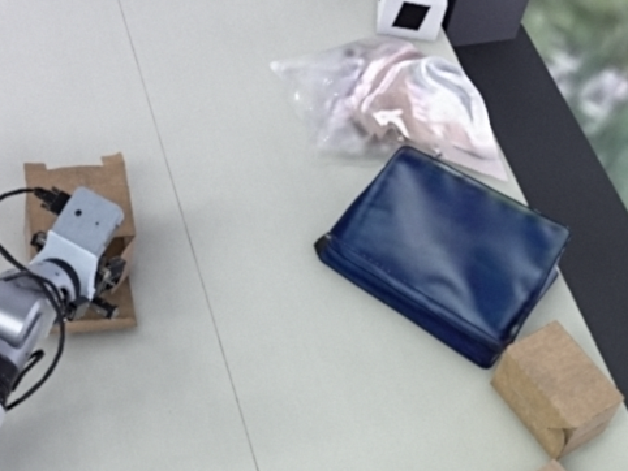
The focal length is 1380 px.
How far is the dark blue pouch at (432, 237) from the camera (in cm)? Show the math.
Real size ≈ 21.7 cm
Endpoints: (363, 191), (535, 305)
Size in the image = √((535 − 363)² + (305 − 191)²) = 206 px
Distance = focal length × real size ÷ size in the image = 1380 × 21.7 ÷ 206 = 145.4 cm
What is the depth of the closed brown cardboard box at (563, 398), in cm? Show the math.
Real size ≈ 12.2 cm
Endpoints: (516, 341), (595, 437)
Size in the image = √((595 − 516)² + (437 − 341)²) = 124 px
Distance = focal length × real size ÷ size in the image = 1380 × 12.2 ÷ 124 = 135.8 cm
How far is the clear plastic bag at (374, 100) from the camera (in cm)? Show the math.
Real size ≈ 23.3 cm
Endpoints: (286, 93), (485, 110)
Size in the image = √((485 − 286)² + (110 − 93)²) = 200 px
Distance = focal length × real size ÷ size in the image = 1380 × 23.3 ÷ 200 = 160.8 cm
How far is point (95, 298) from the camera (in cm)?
126.1
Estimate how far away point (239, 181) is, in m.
1.51
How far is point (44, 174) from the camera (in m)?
1.40
